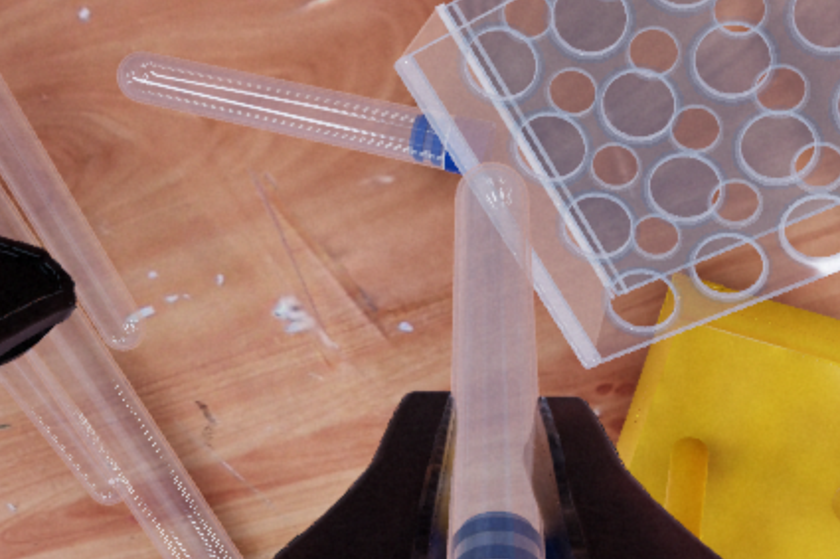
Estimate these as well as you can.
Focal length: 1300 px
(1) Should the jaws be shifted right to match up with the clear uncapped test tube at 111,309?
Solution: nope
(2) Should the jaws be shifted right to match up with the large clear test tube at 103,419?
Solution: nope
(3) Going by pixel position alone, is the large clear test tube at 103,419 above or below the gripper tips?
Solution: above
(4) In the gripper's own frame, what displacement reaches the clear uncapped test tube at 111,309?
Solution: left 3.6 inches, then down 0.7 inches, then forward 5.9 inches
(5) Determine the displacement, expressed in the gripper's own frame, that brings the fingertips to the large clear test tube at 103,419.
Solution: left 3.8 inches, then down 1.9 inches, then forward 6.0 inches
